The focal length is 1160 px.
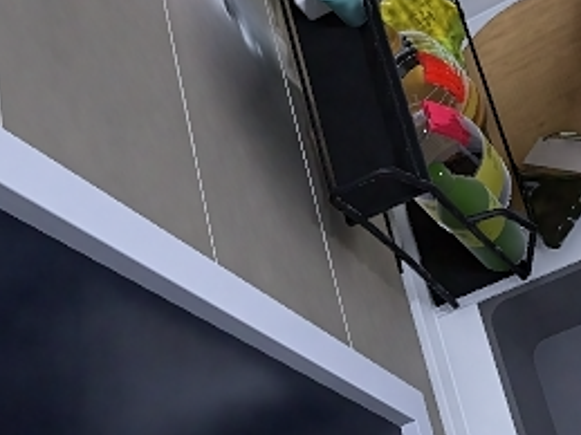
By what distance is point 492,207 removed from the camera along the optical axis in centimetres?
150.7

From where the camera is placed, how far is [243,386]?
104.0 cm

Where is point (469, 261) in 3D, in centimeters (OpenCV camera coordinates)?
(25.9, 6.3, 166.6)

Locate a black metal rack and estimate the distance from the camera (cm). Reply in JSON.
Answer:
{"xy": [362, 79], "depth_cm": 148.4}

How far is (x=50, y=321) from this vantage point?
0.81 meters

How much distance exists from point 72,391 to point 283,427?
0.32 metres

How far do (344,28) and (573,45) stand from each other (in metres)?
0.40

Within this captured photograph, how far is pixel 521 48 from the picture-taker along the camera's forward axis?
1771 mm

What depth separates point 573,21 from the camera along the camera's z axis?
1.75 m

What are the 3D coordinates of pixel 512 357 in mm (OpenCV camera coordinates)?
(326, 205, 1679)

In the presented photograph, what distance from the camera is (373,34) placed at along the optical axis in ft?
4.80

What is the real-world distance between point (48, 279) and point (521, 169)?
1006 millimetres

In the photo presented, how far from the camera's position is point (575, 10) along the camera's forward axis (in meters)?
1.75

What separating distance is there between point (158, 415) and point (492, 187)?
0.84 m

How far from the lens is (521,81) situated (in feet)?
5.74
